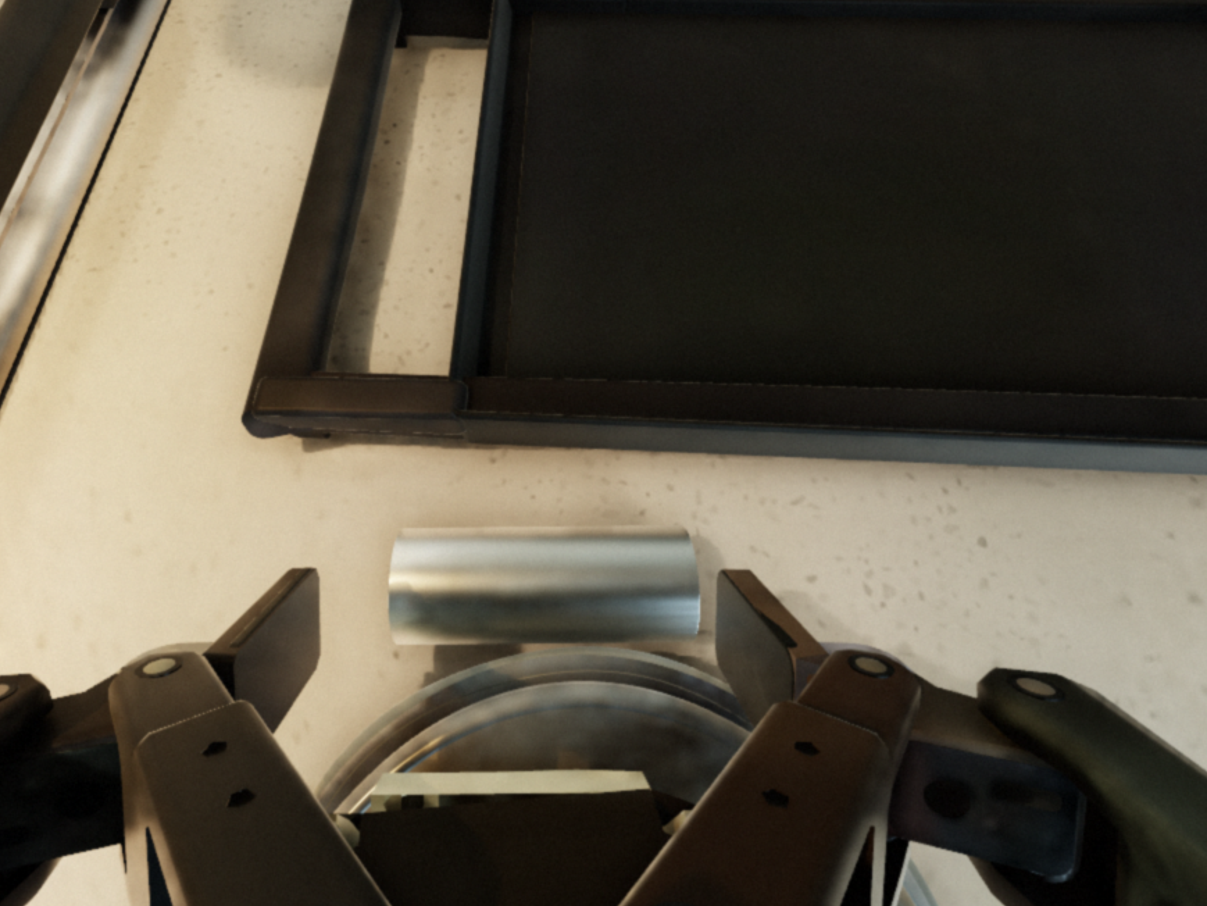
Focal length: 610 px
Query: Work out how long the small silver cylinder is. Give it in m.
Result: 0.079
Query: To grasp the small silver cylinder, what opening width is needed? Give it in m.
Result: 0.030
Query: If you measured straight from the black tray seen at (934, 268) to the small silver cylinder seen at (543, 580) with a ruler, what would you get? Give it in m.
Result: 0.173
